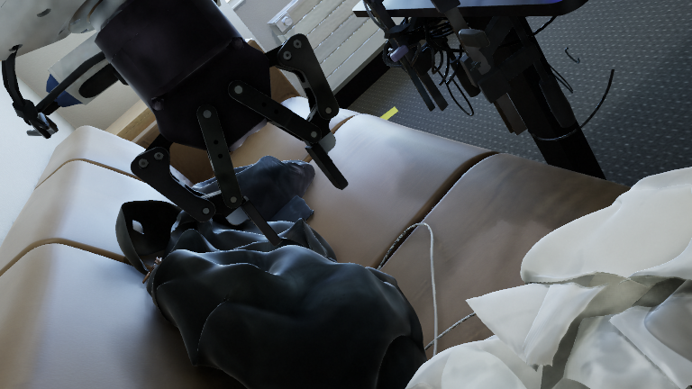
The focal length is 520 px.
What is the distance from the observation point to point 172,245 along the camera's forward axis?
0.718m

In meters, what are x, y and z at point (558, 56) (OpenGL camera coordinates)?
(0.775, 0.505, -1.915)

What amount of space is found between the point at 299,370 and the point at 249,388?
5.1cm

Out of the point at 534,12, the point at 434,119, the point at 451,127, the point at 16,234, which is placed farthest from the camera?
the point at 434,119

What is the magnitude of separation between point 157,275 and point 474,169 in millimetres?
577

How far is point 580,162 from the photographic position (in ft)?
3.185

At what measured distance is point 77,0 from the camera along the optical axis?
10.39 inches

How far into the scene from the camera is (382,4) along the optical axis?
905 millimetres

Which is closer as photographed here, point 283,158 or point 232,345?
point 232,345

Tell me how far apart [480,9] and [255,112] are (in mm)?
437

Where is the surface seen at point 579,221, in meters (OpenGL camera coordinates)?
(0.187, -0.022, -0.418)

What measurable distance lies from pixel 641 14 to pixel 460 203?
1355 millimetres

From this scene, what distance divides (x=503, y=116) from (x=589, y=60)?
1.190 m

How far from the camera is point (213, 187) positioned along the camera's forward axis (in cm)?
119.4

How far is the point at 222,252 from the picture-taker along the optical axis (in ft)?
2.090

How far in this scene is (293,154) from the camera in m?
1.507

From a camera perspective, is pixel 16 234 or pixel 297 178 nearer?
pixel 16 234

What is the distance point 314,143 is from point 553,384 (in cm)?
21.9

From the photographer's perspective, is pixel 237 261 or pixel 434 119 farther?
pixel 434 119

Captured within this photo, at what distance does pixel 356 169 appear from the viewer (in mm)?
1191

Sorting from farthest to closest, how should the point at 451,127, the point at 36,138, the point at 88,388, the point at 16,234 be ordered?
1. the point at 451,127
2. the point at 36,138
3. the point at 16,234
4. the point at 88,388

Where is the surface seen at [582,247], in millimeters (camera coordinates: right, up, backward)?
(175, -39, -388)

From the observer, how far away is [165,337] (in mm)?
565
